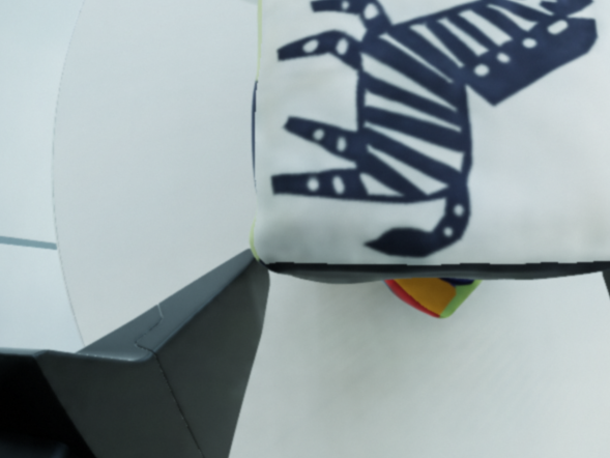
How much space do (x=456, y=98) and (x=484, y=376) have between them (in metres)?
0.184

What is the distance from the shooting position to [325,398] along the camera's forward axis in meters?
0.237

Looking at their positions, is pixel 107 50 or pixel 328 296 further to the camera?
pixel 107 50

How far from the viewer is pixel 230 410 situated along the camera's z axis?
9.3 cm

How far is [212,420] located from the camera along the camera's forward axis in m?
0.086

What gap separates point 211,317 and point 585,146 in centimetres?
7.5

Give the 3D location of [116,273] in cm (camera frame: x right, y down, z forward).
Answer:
(-11.4, 2.4, 27.1)

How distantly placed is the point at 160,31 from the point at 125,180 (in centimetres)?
9.9

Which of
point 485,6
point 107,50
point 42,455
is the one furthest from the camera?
point 107,50

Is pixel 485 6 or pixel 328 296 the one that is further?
pixel 328 296

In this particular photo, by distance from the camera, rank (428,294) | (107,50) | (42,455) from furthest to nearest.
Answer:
(107,50)
(428,294)
(42,455)

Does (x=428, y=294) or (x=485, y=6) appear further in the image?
(x=428, y=294)

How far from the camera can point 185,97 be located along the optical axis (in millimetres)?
276

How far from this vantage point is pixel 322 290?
0.245 m

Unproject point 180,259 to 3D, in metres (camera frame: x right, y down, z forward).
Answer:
(-0.071, 0.016, 0.263)

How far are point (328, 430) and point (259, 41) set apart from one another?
0.203m

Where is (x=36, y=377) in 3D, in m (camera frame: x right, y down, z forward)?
(-0.032, 0.016, 0.048)

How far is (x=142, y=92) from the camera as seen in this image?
28.3 centimetres

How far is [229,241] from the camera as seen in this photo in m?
0.258

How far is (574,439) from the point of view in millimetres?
206

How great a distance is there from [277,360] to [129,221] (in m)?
0.120

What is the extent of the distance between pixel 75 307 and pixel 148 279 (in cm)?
5.9

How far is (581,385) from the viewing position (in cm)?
21.0
